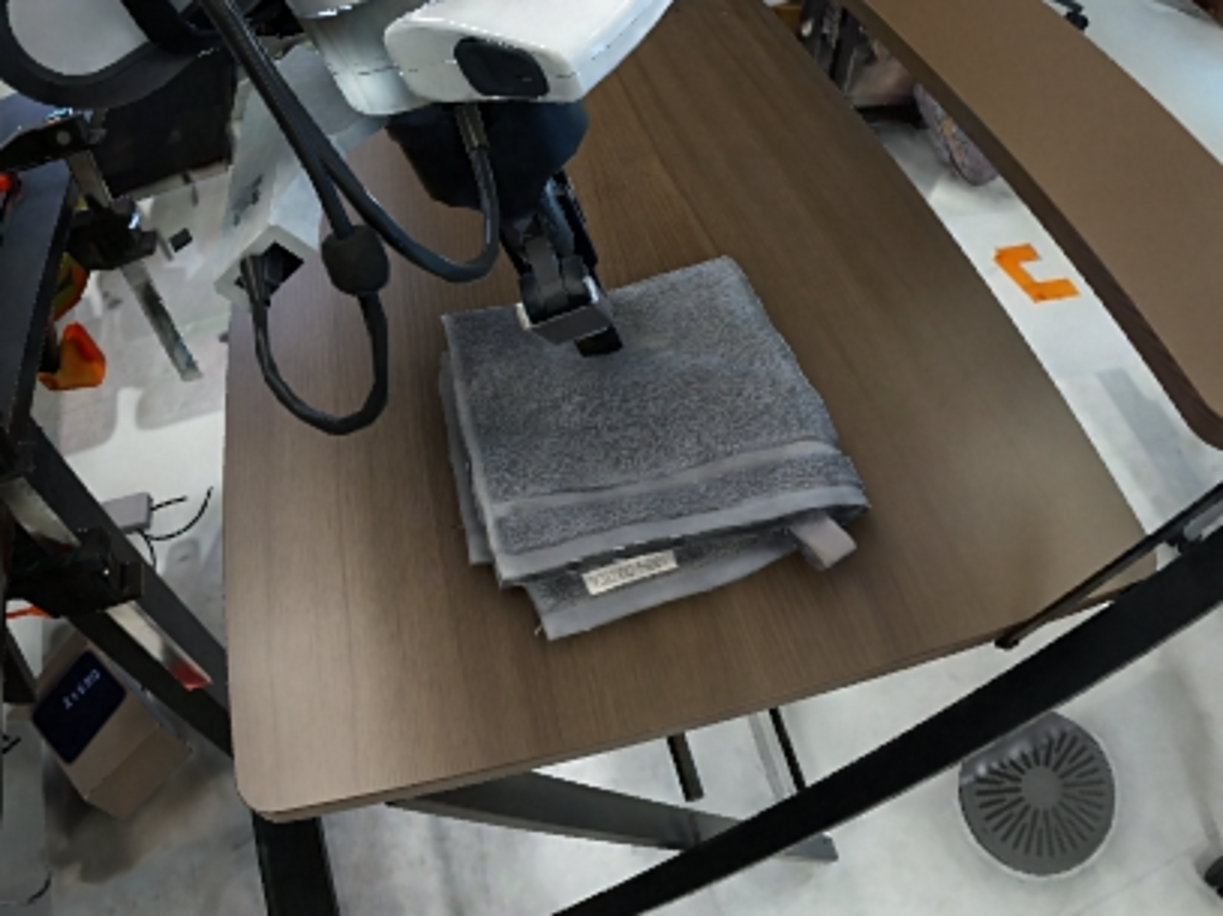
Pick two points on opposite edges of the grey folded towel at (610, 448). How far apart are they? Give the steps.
Physical size: about 17.6 cm
Edges: (457, 489), (816, 395)
Apparent size = sqrt((816 - 457)^2 + (489 - 395)^2) = 371 px
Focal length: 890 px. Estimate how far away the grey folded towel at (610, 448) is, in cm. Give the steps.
Depth = focal length * physical size / apparent size = 890 * 17.6 / 371 = 42.2 cm
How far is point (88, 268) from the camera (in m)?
0.509
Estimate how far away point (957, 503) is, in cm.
42.3
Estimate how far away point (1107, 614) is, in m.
0.407
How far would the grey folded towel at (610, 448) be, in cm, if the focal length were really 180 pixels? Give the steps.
Depth = focal length * physical size / apparent size = 180 * 17.6 / 371 = 8.5 cm
